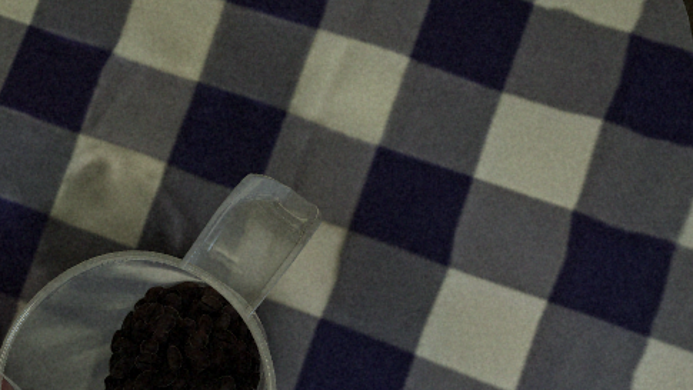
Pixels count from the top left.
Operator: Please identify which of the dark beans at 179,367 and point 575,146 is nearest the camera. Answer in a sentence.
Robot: The dark beans at 179,367 are closest.
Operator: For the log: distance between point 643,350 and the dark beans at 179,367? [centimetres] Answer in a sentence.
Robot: The distance is about 19 cm.
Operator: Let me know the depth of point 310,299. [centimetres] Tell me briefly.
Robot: About 24 cm.
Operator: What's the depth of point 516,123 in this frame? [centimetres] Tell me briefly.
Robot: Looks like 26 cm.
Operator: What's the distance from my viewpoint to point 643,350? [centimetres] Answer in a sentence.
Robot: Point 643,350 sits about 25 cm away.
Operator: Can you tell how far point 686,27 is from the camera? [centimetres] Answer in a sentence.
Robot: It's 27 cm away.
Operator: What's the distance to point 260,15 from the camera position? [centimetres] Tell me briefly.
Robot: 26 cm.
